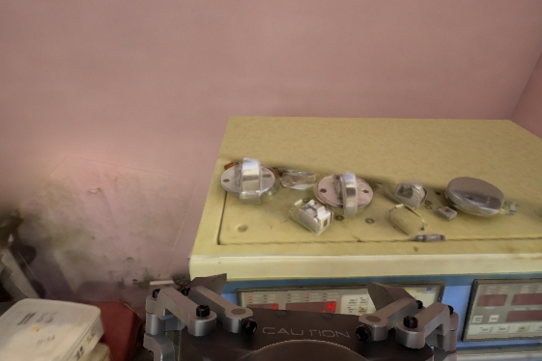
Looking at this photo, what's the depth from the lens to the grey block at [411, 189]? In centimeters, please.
The camera is 42 cm from the grey block at [411, 189].
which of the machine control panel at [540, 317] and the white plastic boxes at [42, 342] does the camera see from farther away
The white plastic boxes is farther.
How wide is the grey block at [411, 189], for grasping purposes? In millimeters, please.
Somewhere near 41 mm.
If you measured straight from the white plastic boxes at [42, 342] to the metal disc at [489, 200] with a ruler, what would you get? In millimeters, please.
They're about 1015 mm apart.
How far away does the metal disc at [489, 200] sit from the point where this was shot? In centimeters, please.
Around 41 cm.
